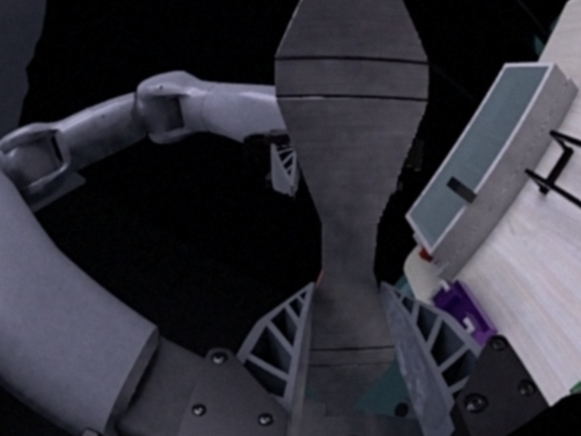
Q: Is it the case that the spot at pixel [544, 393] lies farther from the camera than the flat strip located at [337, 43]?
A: Yes
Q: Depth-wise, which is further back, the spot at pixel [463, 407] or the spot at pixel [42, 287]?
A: spot at pixel [42, 287]
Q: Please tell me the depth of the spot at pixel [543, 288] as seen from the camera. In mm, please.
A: 208
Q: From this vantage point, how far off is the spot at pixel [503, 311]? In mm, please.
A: 246
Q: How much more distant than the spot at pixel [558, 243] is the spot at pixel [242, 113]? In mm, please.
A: 162
